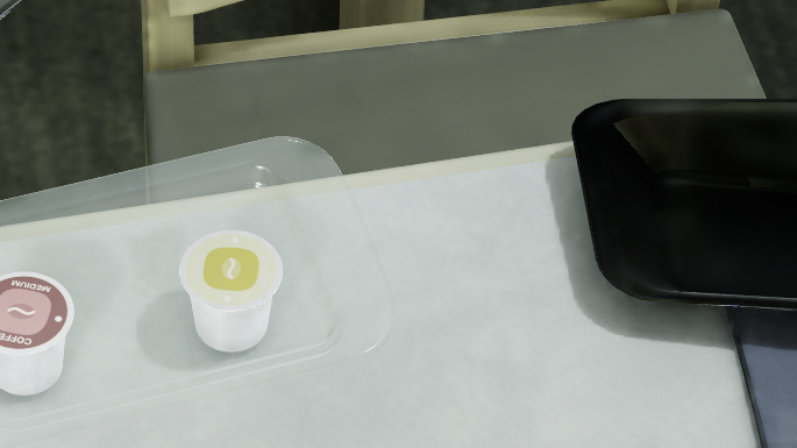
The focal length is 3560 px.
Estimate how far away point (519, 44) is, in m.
2.308
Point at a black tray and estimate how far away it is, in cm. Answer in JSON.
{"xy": [709, 187], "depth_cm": 185.1}
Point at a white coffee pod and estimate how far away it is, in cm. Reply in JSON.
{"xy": [234, 288], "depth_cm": 174.3}
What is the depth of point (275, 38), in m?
2.333
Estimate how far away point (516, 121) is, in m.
2.265
